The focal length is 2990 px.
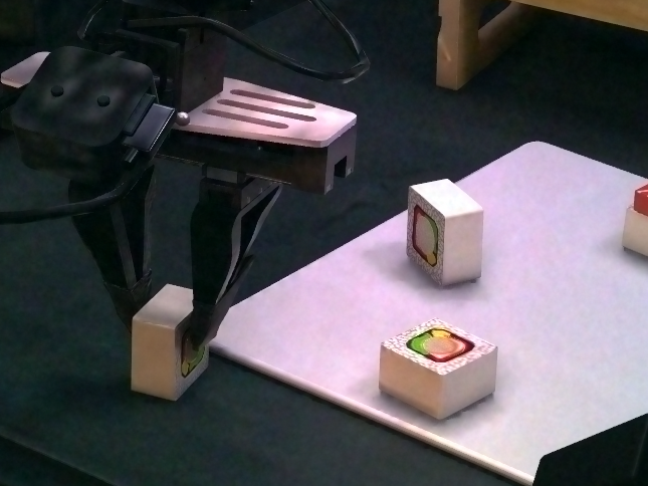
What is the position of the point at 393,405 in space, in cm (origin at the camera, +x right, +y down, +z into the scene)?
(3.0, 7.0, 129.9)

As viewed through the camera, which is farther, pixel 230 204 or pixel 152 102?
pixel 230 204

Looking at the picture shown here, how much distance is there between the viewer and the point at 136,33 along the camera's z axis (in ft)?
4.017

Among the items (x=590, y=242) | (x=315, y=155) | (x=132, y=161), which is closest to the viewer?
(x=132, y=161)

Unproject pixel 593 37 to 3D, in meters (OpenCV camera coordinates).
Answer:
(0.151, -0.115, 1.678)

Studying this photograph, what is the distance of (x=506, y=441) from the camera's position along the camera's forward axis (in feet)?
4.184

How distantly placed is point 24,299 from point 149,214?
105mm

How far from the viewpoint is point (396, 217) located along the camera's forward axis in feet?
4.789

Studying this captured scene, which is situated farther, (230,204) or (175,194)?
(175,194)

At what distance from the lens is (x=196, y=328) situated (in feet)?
4.260

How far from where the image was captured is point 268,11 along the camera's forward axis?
1700 millimetres

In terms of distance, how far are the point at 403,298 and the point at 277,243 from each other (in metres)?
0.086

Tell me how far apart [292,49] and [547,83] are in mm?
143

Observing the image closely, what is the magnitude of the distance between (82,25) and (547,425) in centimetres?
26.2

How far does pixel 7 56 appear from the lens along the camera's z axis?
1.555 meters

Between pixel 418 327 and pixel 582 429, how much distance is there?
8.6cm

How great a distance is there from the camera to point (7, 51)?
1561 mm

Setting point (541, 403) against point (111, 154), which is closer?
point (111, 154)

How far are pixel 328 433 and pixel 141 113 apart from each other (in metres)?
0.191

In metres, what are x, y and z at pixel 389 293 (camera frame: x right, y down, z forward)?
(0.030, 0.024, 1.390)

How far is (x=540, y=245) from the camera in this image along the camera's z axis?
1438 millimetres

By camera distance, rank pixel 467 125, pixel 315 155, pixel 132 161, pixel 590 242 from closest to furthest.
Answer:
pixel 132 161 → pixel 315 155 → pixel 590 242 → pixel 467 125

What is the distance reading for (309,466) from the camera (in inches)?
49.72
